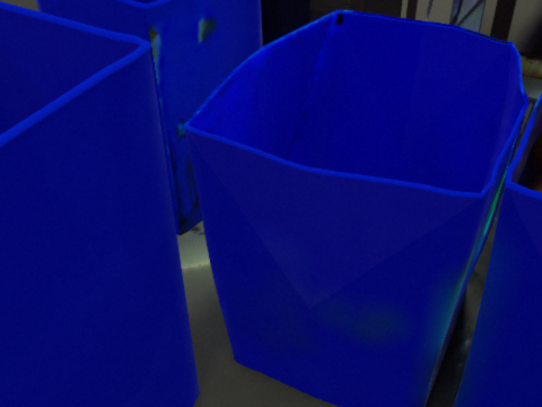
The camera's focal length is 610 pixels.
How far into the scene is the large blue bin located at (355, 274), counting from the camera? Roughly is fine. Answer in a sentence. The depth of the large blue bin located at (355, 274) is 4 ft.
Estimate the distance between the camera and point (101, 299). Roughly is fine. Answer in a sentence. From where the picture was taken, point (101, 299) is about 4 ft away.
camera to point (19, 88) distance pls
Roughly is fine. Answer in a sentence. Relative to the camera, point (19, 88) sits at a depth of 4 ft.
I want to know how far point (242, 297) is from the camera. Roughly is fine. Answer in a sentence. From the viewpoint of this photo, point (242, 297) is 5 ft away.
